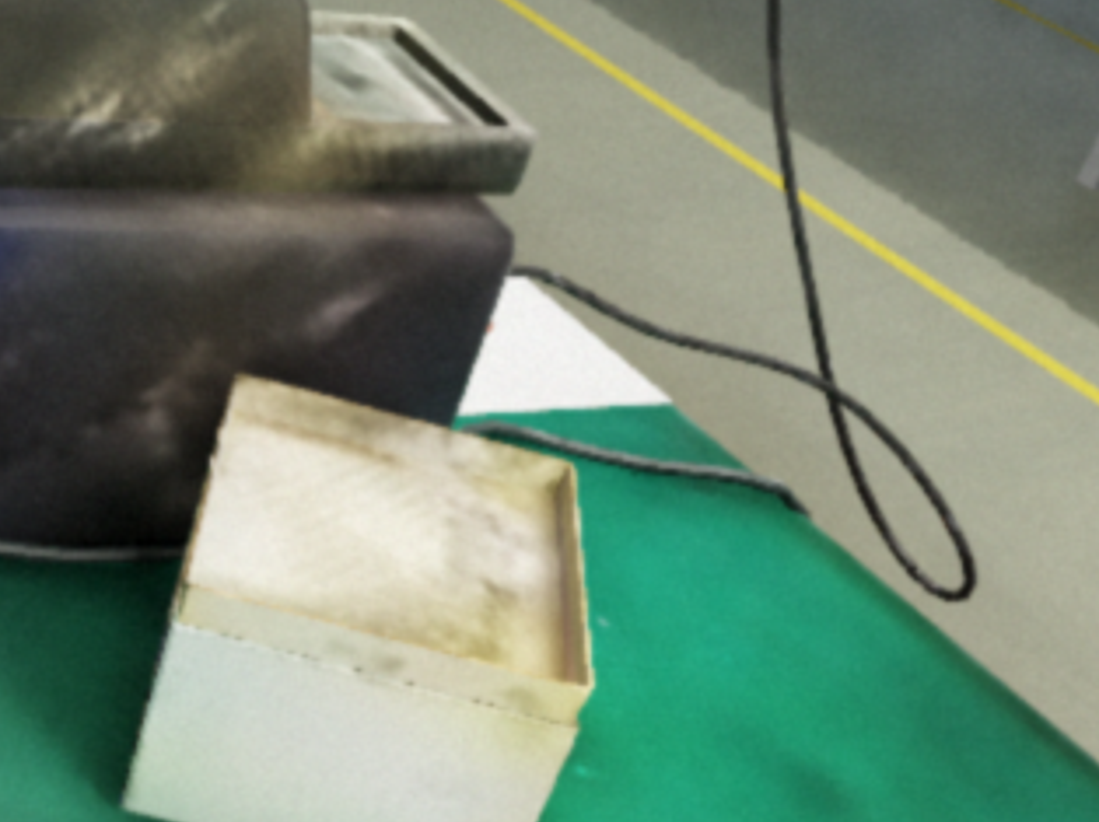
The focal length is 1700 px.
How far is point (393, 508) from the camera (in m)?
0.367
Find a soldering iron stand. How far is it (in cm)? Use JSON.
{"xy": [47, 8], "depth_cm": 34.8}
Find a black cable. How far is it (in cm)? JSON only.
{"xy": [841, 400], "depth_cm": 52.3}
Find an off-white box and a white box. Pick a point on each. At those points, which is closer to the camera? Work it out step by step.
Off-white box: pixel (418, 519), depth ≈ 36.6 cm
White box: pixel (428, 781), depth ≈ 33.2 cm
Compare the depths: 33.2 < 36.6
Answer: white box
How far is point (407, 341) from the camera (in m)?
0.413
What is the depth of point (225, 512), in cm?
35.0
